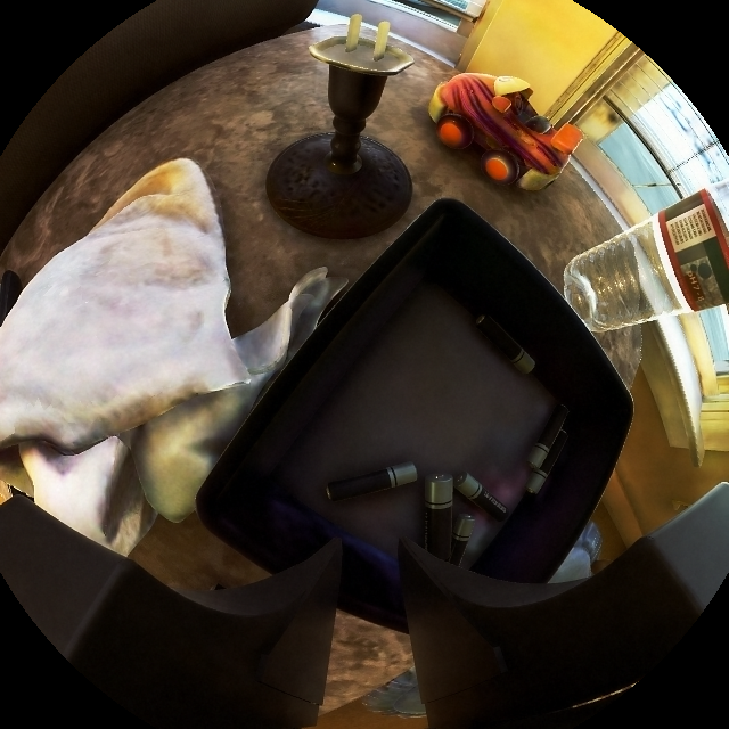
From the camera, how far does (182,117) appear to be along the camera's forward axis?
14.3cm

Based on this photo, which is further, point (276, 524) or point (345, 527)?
point (345, 527)

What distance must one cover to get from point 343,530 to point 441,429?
0.241ft

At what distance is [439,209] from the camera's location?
0.354 ft

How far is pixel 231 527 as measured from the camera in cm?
8.6

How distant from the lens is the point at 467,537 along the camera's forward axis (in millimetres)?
132

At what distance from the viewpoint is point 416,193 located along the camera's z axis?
16.4 cm

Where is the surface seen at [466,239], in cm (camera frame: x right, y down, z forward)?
(4.7, -5.8, 12.0)

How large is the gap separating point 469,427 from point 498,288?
7.5 cm

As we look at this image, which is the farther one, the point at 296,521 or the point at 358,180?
the point at 358,180

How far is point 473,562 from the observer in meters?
0.142

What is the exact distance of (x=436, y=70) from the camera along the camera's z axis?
7.49 inches

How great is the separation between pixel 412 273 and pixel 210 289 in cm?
9.3

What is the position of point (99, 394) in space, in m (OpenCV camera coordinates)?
(-0.089, 0.010, 0.068)

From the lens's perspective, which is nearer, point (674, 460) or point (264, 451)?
point (264, 451)

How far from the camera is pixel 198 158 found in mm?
143

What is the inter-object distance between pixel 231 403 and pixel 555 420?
0.174 meters

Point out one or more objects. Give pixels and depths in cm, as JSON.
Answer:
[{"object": "dark candlestick", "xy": [309, 181], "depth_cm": 14.1}, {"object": "orange toy vehicle", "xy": [509, 114], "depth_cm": 13.0}, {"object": "battery", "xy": [434, 505], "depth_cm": 12.9}]
